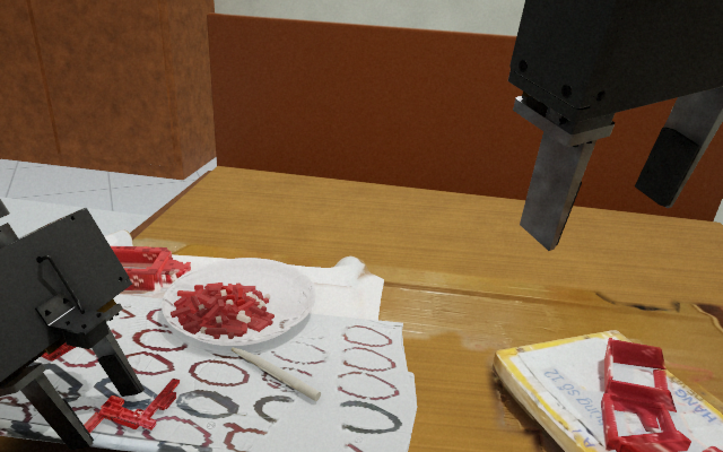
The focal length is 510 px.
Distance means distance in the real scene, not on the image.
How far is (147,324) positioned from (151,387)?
104 mm

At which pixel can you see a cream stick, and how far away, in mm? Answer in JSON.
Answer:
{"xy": [282, 377], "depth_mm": 504}

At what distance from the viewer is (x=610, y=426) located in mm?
722

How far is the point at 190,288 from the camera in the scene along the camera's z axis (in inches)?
25.40

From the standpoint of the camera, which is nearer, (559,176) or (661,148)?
(559,176)

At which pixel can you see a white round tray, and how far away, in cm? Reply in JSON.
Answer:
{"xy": [288, 310], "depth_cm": 61.7}

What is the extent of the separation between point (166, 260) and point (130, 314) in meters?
0.093

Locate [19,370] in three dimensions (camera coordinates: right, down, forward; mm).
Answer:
(-263, 111, 392)

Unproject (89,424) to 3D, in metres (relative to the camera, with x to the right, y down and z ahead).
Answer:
(-0.236, 0.172, 0.444)

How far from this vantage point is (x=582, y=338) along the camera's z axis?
936 millimetres

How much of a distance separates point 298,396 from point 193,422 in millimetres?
98

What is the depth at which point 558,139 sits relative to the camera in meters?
0.223

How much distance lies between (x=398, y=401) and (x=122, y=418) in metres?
0.251

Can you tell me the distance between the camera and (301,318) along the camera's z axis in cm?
58.1

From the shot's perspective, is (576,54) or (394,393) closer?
(576,54)

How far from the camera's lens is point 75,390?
1.589 ft

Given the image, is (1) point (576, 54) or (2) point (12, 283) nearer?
(1) point (576, 54)

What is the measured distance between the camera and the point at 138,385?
0.471m

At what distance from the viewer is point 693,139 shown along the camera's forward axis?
29.0cm
